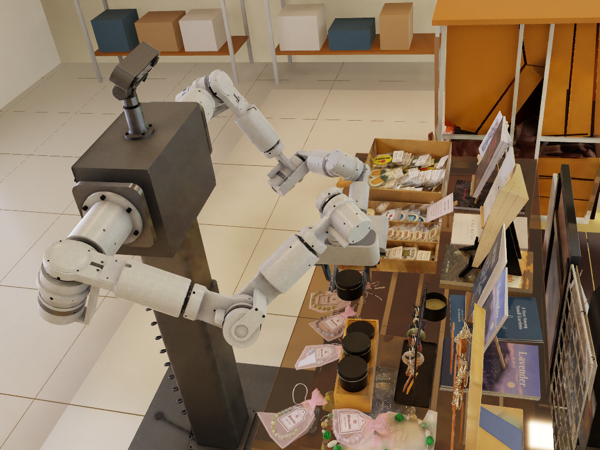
what is distance of the pink pouch at (x=354, y=426) to the camera
Give it in cm. Just the number.
Answer: 138
what is distance of the spot at pixel (x=448, y=120) to the camera
Give it in cm. Just the number.
Answer: 309
what is distance of the small sign card at (x=447, y=201) to the camera
Give it in cm. Just the number.
Answer: 190
what is distance of the wire grid panel at (x=577, y=399) to the camera
Give it in cm. Just the number.
Answer: 138
